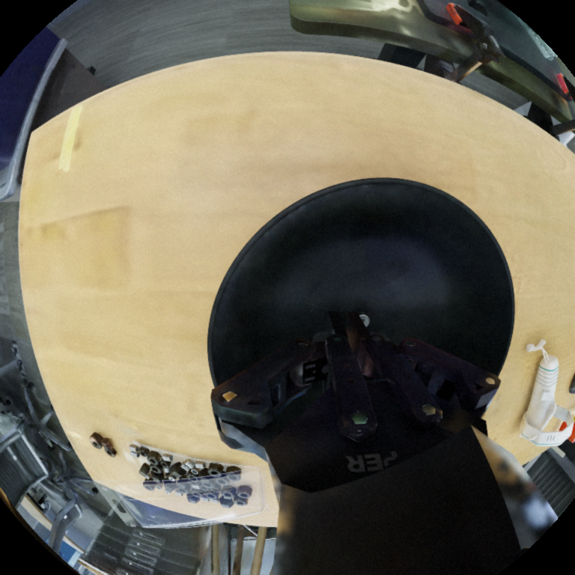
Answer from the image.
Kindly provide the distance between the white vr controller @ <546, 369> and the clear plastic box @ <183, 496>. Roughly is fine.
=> About 46 centimeters apart.
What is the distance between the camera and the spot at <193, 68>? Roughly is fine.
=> About 15 centimeters from the camera.
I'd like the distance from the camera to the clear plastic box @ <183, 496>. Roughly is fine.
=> The camera is 17 centimeters from the clear plastic box @ <183, 496>.
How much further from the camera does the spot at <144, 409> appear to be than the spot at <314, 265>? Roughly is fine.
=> That's about 4 centimeters.
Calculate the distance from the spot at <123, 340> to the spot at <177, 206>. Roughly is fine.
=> 14 centimeters or so.
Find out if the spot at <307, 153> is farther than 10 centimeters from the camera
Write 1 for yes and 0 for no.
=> 1
